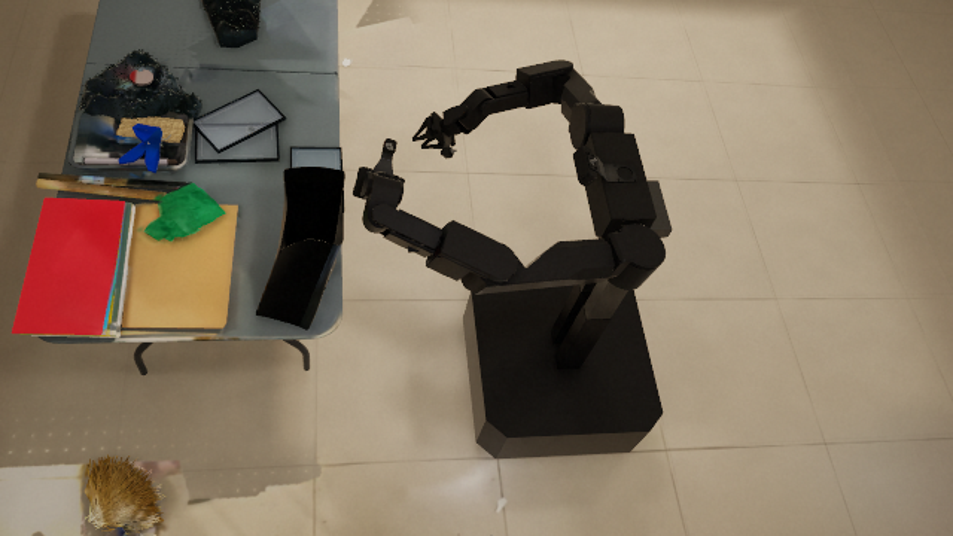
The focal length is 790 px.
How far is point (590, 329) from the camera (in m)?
2.415
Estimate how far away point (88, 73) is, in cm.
235.8
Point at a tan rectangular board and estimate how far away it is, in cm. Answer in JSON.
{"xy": [170, 274], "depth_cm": 202.5}
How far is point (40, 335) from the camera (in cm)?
188.4
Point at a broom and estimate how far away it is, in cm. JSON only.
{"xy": [110, 492], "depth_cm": 237.4}
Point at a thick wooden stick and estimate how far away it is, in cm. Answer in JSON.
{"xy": [42, 183], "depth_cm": 210.4}
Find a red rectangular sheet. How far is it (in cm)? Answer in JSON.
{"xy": [69, 247], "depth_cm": 199.9}
